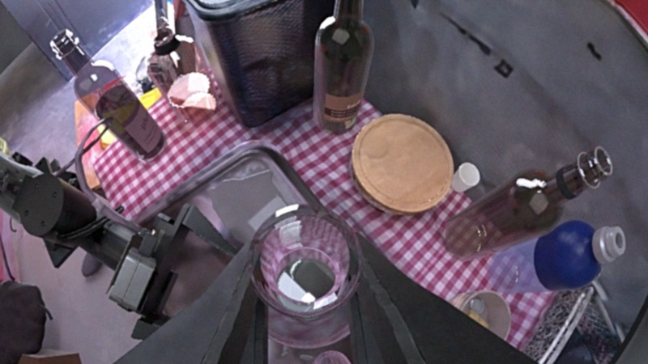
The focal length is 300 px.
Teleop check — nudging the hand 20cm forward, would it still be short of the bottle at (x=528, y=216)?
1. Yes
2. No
2

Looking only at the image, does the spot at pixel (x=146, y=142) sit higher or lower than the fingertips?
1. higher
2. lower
1

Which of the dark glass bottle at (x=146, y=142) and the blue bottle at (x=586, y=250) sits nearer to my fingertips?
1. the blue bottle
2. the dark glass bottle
1

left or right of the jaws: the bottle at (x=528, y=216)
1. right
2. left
1

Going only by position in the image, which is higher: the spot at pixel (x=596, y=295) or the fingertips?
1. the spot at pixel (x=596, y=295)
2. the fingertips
2

